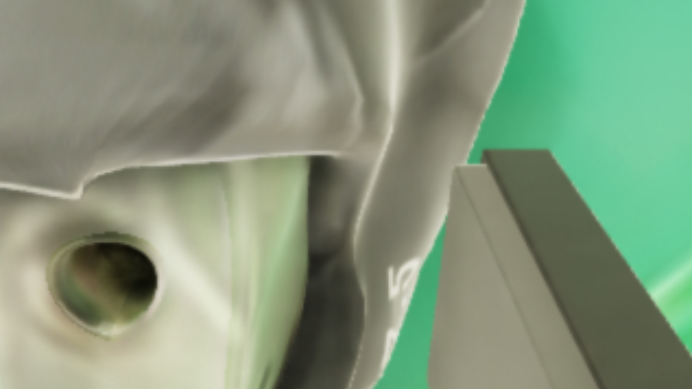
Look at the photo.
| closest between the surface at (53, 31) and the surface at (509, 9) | The surface at (53, 31) |
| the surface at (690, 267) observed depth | 19.1 centimeters |
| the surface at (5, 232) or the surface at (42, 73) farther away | The surface at (5, 232) |
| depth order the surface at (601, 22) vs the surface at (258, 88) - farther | The surface at (601, 22) |
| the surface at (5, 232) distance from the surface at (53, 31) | 3.0 centimeters |
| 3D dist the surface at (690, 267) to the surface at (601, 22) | 4.7 centimeters |
